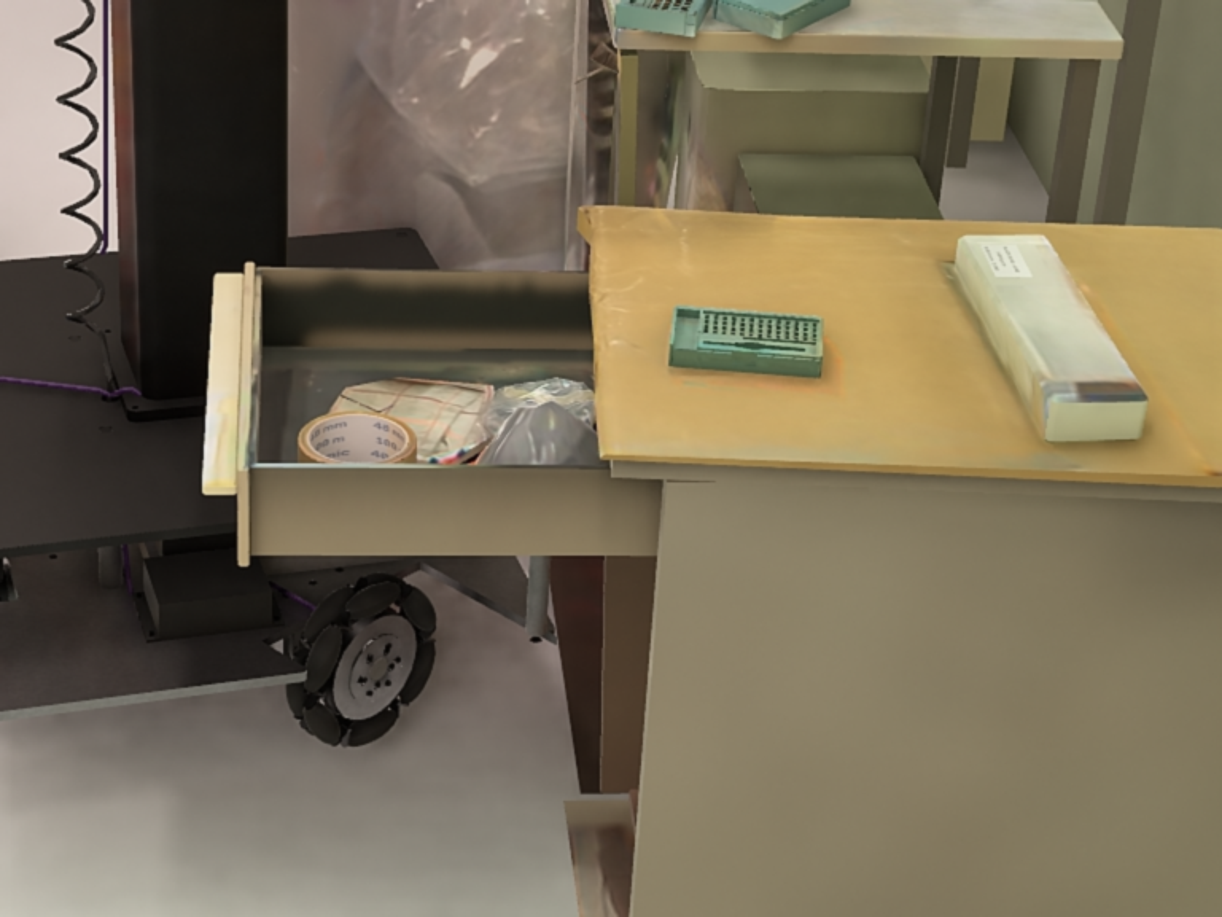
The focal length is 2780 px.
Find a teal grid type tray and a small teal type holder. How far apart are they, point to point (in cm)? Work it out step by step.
Teal grid type tray: pixel (659, 18), depth ≈ 236.3 cm
Small teal type holder: pixel (780, 349), depth ≈ 215.8 cm
Offset across the image ≈ 30.3 cm
Depth offset = 236.3 − 215.8 = 20.5 cm
Total distance = √(offset across the image² + depth offset²) = √(30.3² + 20.5²) = 36.6 cm
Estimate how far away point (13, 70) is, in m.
4.180
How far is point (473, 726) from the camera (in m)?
2.773
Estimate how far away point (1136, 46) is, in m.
3.160
